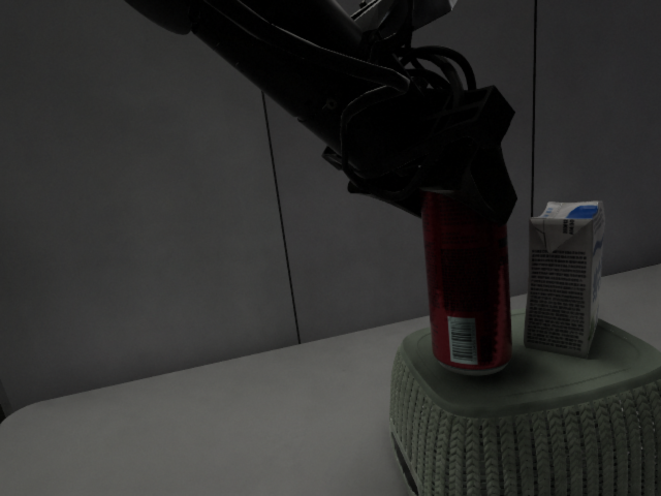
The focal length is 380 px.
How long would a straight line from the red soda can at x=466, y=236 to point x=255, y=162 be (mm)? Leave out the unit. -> 346
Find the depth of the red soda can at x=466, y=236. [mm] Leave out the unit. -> 245
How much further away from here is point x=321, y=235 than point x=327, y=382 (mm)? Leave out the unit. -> 81
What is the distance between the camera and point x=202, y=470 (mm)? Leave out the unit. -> 363
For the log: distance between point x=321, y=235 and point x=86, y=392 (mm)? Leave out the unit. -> 394
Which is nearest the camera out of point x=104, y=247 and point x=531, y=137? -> point x=104, y=247
